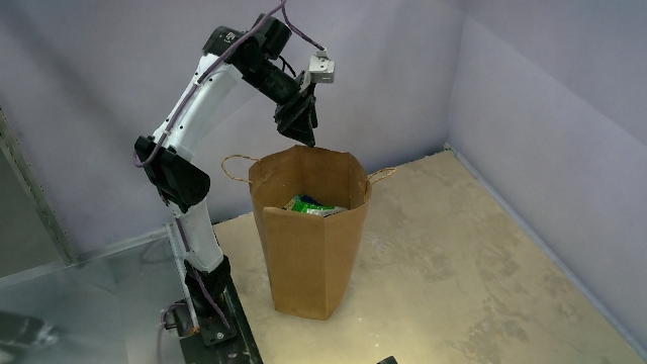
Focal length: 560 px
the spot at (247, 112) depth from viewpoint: 1.32 meters
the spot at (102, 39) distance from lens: 1.08 meters
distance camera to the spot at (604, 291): 1.20 meters
